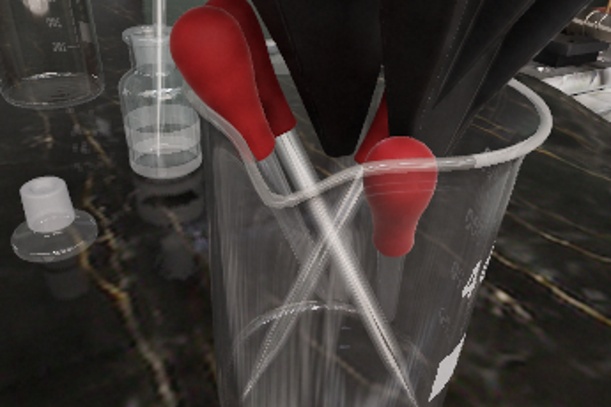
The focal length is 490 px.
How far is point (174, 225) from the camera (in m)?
0.254
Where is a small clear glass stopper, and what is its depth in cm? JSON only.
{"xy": [59, 234], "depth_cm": 22.9}
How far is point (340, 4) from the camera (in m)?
0.120
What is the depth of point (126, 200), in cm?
27.2
